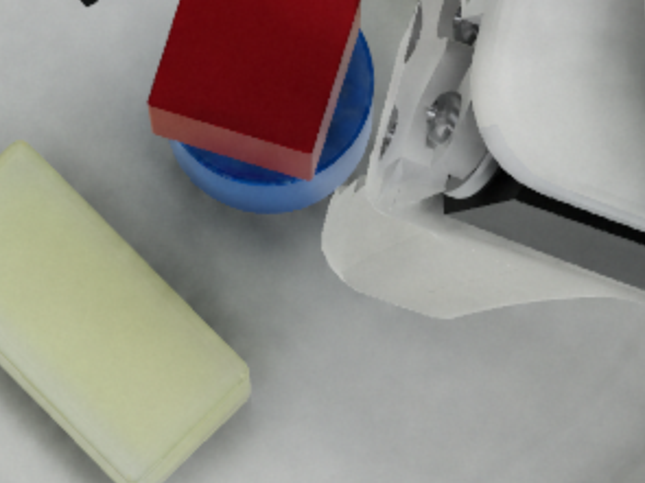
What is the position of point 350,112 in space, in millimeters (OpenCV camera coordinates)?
(3, -15, 666)

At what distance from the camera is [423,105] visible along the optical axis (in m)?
0.527

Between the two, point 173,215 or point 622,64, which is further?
point 173,215

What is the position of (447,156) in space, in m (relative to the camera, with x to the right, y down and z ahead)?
(0.012, -0.008, 0.524)

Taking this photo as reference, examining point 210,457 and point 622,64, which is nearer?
point 622,64

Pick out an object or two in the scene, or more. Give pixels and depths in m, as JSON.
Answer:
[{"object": "pale yellow block", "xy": [25, 252], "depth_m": 0.665}, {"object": "red cube", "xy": [241, 86], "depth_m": 0.646}]

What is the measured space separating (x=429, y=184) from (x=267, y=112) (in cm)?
11.8

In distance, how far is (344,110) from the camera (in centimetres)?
66.6

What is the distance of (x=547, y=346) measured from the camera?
68.4 centimetres

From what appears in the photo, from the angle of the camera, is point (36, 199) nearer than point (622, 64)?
No

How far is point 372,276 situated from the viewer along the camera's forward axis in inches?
22.88

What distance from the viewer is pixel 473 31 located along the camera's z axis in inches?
20.67

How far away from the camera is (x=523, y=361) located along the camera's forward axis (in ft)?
2.244

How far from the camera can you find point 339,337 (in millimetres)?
684

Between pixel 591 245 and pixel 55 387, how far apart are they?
0.468ft

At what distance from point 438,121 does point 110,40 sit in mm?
172

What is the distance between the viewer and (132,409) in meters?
0.662
